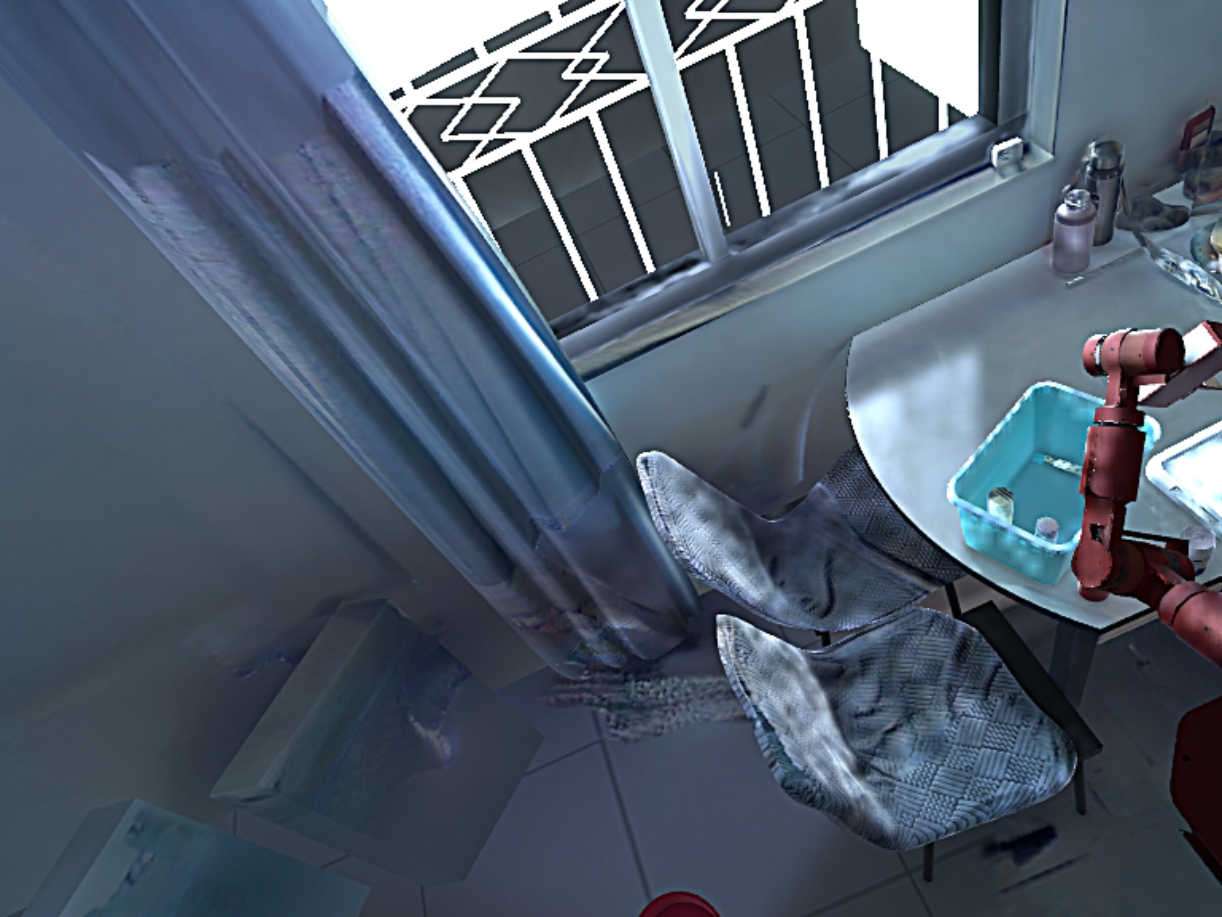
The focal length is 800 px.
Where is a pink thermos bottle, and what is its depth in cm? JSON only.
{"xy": [1073, 223], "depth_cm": 167.3}
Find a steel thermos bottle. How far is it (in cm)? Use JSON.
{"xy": [1103, 191], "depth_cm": 168.9}
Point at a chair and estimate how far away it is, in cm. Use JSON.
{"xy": [895, 747], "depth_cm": 157.1}
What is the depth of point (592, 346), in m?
1.774
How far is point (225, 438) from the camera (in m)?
1.568
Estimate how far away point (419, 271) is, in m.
1.231
